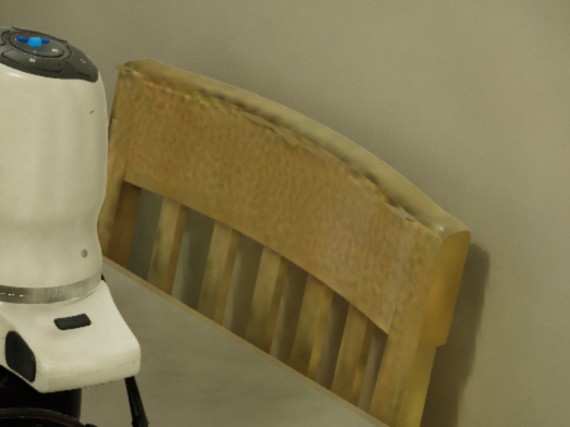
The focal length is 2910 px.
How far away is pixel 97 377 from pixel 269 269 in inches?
29.47

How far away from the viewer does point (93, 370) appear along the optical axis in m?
1.614

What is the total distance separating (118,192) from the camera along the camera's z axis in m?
2.468

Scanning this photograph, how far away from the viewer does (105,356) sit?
5.305ft

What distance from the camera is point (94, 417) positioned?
7.092 feet

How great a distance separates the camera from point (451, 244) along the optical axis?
2.175m

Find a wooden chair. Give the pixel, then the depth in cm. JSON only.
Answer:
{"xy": [373, 248], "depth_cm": 223.9}

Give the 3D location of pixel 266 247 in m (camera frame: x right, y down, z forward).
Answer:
(-0.015, 0.028, 2.361)

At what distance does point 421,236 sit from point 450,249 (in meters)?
0.025

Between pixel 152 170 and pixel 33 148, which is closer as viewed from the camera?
pixel 33 148

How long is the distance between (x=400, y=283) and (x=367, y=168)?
0.107m

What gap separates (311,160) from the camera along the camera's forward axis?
90.89 inches

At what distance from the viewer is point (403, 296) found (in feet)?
7.220

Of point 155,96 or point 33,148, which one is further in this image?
point 155,96

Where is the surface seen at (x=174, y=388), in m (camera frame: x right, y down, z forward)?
(-0.084, 0.133, 2.213)

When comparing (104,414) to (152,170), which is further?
(152,170)

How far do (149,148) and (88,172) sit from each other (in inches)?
32.38

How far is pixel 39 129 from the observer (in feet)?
5.237
